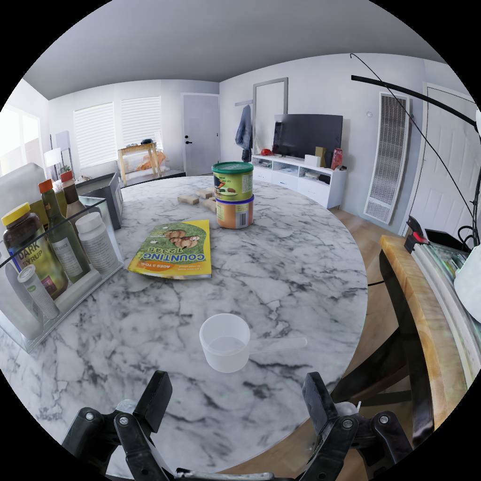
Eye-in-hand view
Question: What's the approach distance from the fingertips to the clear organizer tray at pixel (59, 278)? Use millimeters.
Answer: 70 millimeters

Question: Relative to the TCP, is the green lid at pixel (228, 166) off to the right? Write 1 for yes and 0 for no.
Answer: 0

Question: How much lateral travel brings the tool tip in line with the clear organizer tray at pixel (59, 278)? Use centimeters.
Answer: Left 24.7 centimeters

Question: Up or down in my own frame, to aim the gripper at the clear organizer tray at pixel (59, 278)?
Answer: Up

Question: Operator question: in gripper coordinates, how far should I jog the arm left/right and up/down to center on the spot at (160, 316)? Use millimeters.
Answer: Left 99 millimeters and down 24 millimeters

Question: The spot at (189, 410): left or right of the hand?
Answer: Left

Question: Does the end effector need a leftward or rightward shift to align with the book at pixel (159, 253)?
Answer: Left

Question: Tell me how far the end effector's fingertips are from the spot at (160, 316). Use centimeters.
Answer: 14.7 centimeters

